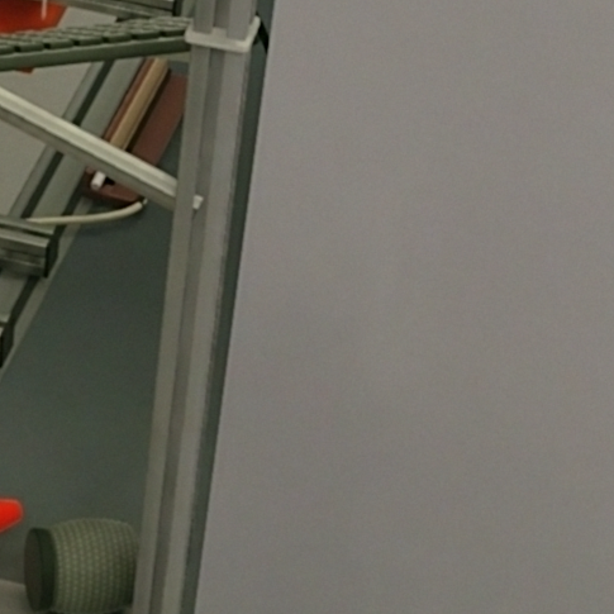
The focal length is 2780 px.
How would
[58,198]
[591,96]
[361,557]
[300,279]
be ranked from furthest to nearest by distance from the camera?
[58,198], [361,557], [300,279], [591,96]

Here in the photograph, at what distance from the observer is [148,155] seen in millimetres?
2286

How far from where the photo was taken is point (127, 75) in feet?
7.877

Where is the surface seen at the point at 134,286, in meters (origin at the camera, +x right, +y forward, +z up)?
(-0.133, 2.151, 0.016)

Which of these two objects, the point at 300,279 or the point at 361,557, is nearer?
the point at 300,279

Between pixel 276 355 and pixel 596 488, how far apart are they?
20.5 centimetres

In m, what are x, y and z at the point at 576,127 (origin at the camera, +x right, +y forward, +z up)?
(0.147, 1.512, 0.098)

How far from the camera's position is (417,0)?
1.488 metres

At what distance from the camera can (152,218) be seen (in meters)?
2.229

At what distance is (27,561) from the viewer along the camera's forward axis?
1.839m

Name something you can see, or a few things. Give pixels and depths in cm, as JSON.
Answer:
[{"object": "grey cylinder", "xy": [80, 552], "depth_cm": 180.7}]

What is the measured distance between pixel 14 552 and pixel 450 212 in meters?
0.483

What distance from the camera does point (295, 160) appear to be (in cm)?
156.0

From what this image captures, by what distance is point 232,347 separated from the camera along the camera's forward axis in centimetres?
164.3

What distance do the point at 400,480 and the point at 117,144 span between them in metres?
0.662

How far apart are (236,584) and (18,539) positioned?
216 millimetres

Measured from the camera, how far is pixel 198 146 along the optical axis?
1.581 m

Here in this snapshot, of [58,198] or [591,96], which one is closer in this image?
[591,96]
